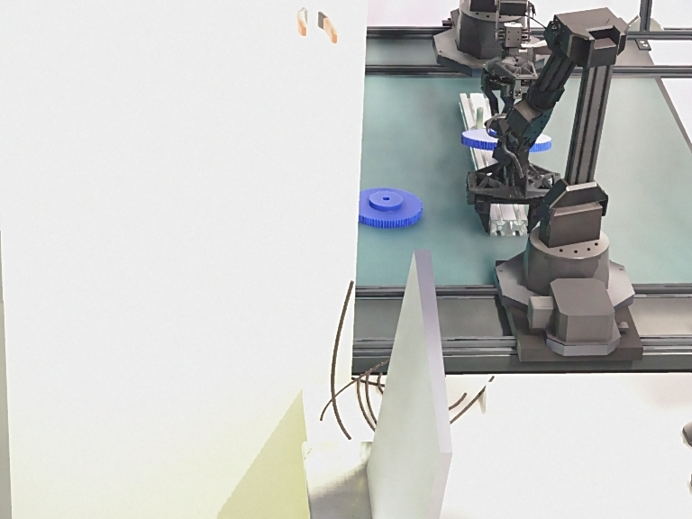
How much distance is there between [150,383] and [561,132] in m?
1.11

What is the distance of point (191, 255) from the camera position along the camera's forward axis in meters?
3.31

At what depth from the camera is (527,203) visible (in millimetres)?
3769

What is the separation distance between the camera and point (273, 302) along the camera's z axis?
132.07 inches

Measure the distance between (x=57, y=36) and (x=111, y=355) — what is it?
50.2 cm

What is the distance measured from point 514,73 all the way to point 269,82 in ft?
2.57

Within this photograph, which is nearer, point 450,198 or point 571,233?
point 571,233

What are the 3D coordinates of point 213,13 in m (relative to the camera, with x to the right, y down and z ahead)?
(-0.177, -0.330, 3.136)

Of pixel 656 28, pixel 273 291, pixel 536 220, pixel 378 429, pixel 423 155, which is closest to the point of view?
pixel 378 429

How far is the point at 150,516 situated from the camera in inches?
138.36

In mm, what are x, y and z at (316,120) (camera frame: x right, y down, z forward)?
(-40, -192, 3223)

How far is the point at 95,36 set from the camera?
3139mm

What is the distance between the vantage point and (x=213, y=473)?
3.49 m

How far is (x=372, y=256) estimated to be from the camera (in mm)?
3747

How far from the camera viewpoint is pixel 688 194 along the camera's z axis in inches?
156.96

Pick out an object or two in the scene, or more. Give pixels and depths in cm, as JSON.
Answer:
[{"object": "thin rectangular panel", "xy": [422, 459], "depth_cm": 277.7}]

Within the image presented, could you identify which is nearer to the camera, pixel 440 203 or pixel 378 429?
pixel 378 429

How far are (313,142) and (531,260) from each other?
1.602ft
